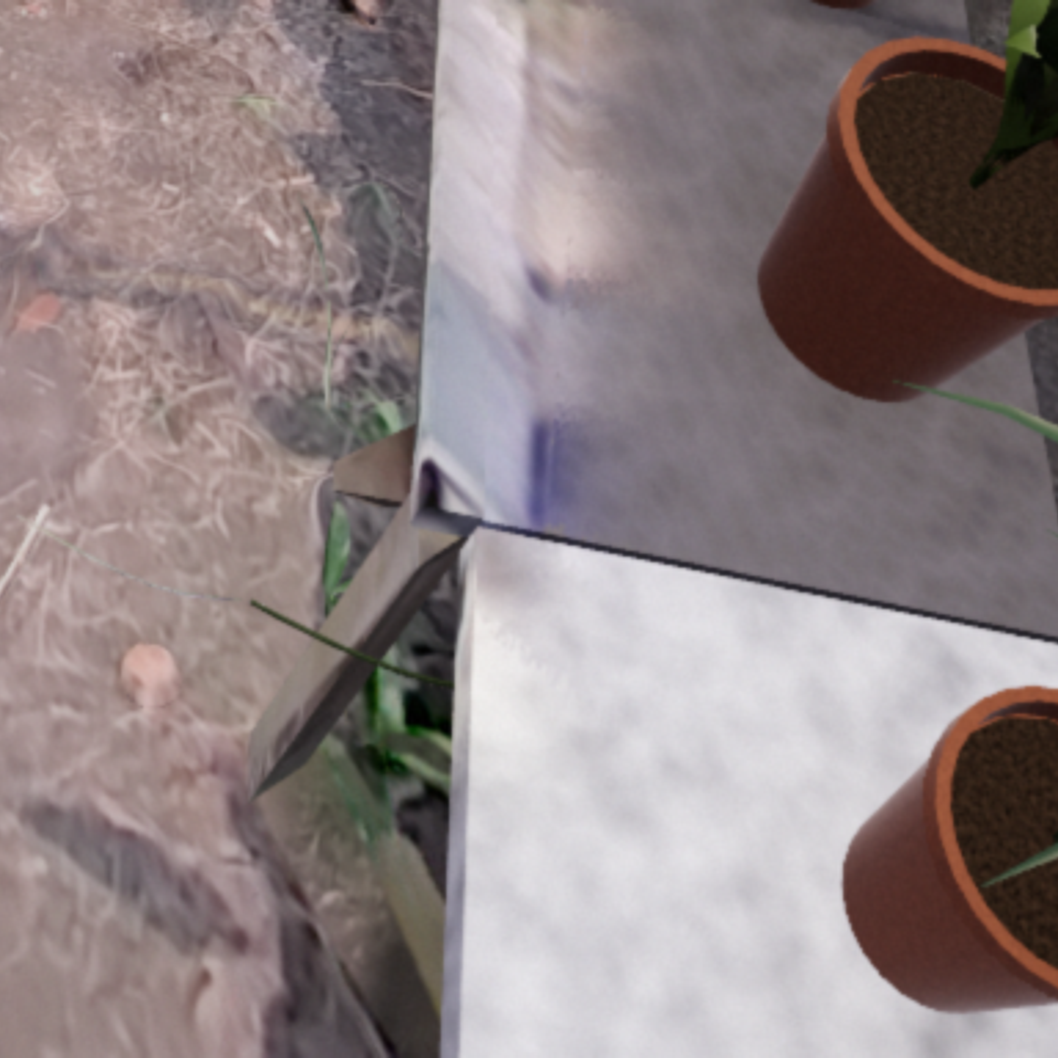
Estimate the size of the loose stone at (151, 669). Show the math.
Actual size ≈ 4.9 cm
Endpoints: (151, 644), (151, 708)
Size in the image = 708 - 644 = 64 px
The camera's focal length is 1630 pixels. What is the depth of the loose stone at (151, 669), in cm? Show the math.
Depth = focal length × actual size / size in the image = 1630 × 4.9 / 64 = 124.8 cm
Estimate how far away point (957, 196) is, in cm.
94.5
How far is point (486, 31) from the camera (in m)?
1.075
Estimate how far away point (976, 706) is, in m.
0.773
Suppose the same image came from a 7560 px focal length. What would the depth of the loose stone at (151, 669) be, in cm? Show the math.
Depth = focal length × actual size / size in the image = 7560 × 4.9 / 64 = 578.8 cm
